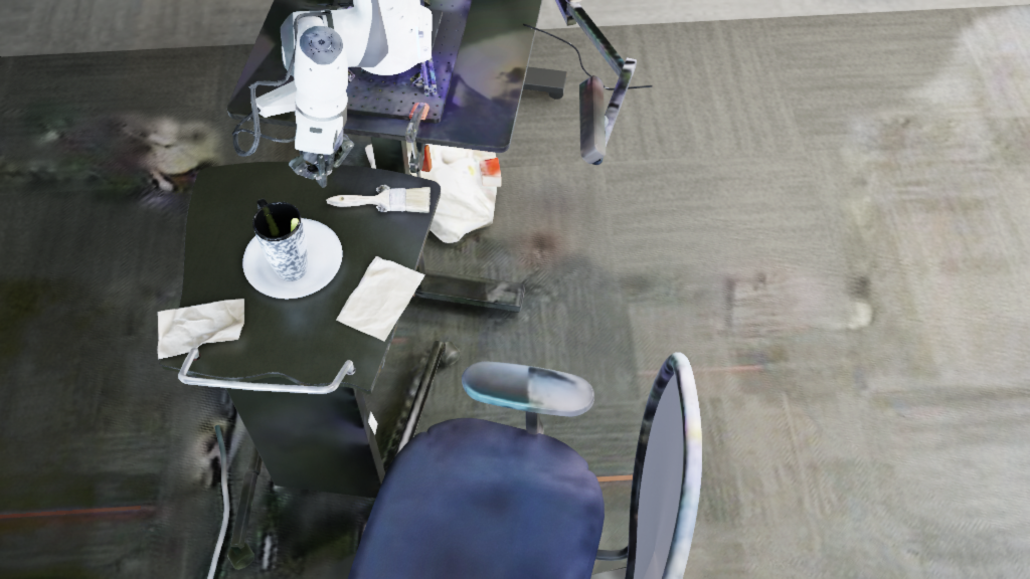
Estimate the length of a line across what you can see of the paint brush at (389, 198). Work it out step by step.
Physical span ≈ 19.9 cm
Endpoints: (330, 197), (429, 199)
Span in the image = sqrt((429 - 330)^2 + (199 - 197)^2) = 99 px
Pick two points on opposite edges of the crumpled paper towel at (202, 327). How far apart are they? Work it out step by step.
Physical span ≈ 15.9 cm
Endpoints: (158, 335), (244, 320)
Span in the image = sqrt((244 - 158)^2 + (335 - 320)^2) = 87 px
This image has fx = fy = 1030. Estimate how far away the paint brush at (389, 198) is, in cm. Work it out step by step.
Distance = focal length * physical span / span in the image = 1030 * 19.9 / 99 = 207.0 cm
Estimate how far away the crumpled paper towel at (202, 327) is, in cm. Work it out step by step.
Distance = focal length * physical span / span in the image = 1030 * 15.9 / 87 = 188.2 cm
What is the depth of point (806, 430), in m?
2.560
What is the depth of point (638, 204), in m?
2.969
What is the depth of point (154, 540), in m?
2.413
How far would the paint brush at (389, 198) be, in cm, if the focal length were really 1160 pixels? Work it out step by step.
Distance = focal length * physical span / span in the image = 1160 * 19.9 / 99 = 233.2 cm
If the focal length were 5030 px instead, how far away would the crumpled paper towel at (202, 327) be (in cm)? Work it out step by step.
Distance = focal length * physical span / span in the image = 5030 * 15.9 / 87 = 919.3 cm
